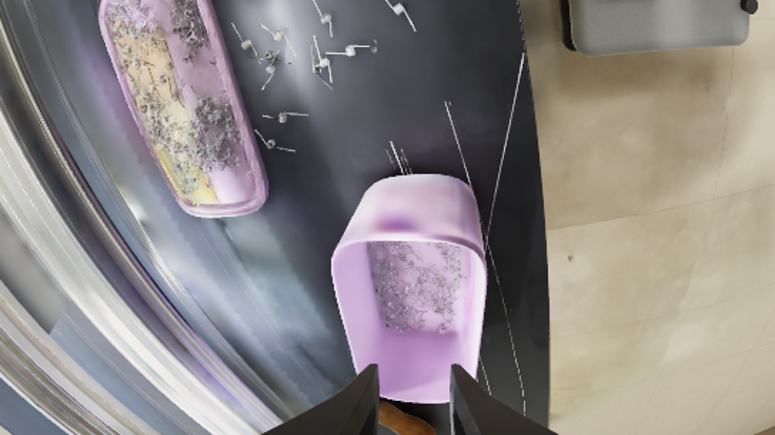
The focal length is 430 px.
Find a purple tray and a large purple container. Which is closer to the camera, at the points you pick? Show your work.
Purple tray: pixel (150, 4), depth ~ 16.9 cm
Large purple container: pixel (404, 331), depth ~ 28.7 cm
Comparison: 16.9 < 28.7
Closer to the camera: purple tray
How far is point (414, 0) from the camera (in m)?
0.169
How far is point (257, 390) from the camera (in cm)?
37.1
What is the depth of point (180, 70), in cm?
18.8
